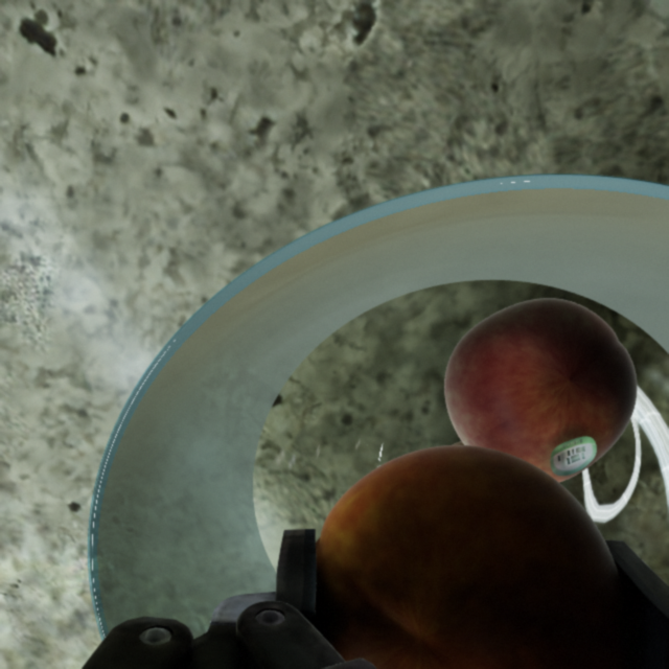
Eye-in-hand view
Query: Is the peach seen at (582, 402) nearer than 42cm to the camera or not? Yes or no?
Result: yes
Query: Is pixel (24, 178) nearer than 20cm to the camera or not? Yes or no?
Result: no
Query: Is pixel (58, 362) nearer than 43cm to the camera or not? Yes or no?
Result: yes
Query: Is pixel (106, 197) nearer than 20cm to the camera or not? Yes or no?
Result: no
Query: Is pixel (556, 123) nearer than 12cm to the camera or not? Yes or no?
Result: no
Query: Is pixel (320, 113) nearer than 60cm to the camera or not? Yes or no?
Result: yes
